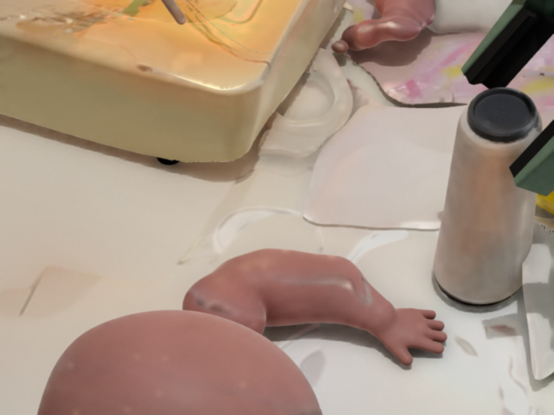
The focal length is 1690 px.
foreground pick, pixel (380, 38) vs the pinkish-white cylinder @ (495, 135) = the pinkish-white cylinder @ (495, 135)
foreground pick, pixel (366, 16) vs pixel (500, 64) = pixel (500, 64)
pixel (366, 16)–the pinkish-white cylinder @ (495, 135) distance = 272 mm
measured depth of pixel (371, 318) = 895 mm
